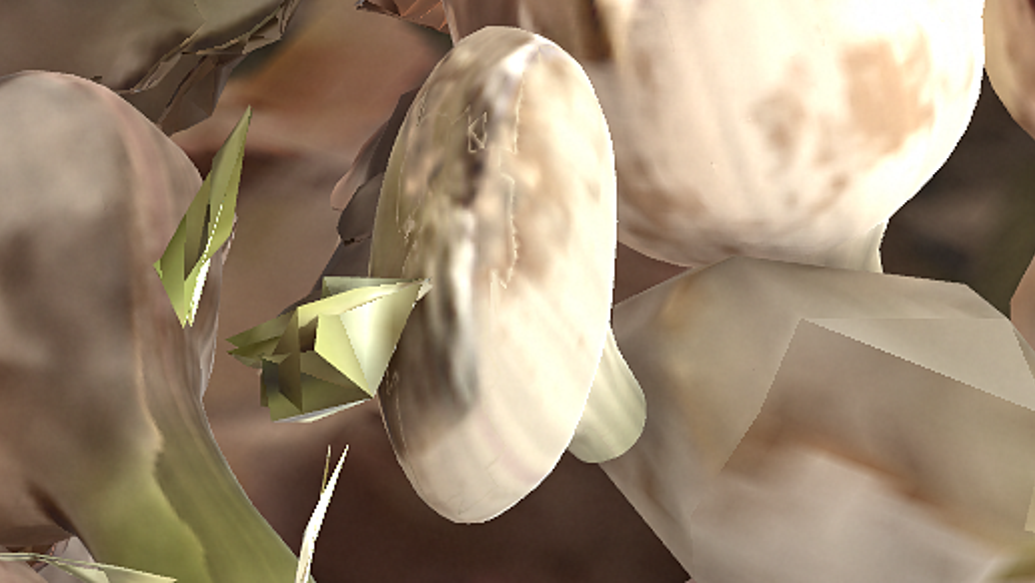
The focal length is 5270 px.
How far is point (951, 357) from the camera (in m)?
0.469
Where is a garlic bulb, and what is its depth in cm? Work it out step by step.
Pixel: (463, 399)
Edge pixels: (464, 38), (523, 496)
Span in the image = sqrt((523 - 464)^2 + (496 - 38)^2) = 462 px
True span: about 4.0 cm
Depth = focal length * true span / span in the image = 5270 * 4.0 / 462 = 45.6 cm
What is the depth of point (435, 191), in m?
0.445
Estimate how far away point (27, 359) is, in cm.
48.8
